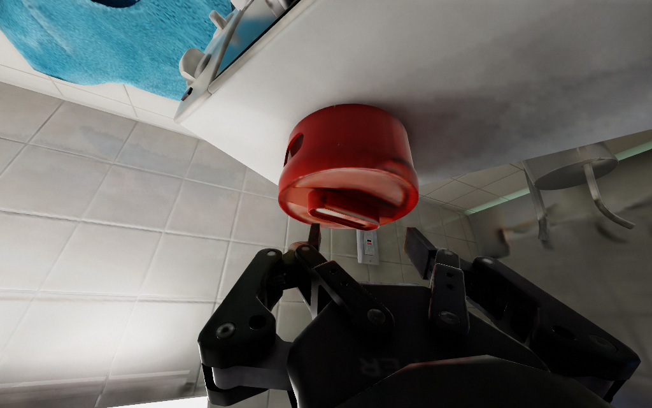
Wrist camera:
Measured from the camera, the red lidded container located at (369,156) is 136mm away.
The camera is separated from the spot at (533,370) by 36mm.
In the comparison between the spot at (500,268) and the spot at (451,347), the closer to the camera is the spot at (451,347).
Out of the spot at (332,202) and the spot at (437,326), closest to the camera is the spot at (437,326).
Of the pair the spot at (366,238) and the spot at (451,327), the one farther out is the spot at (366,238).
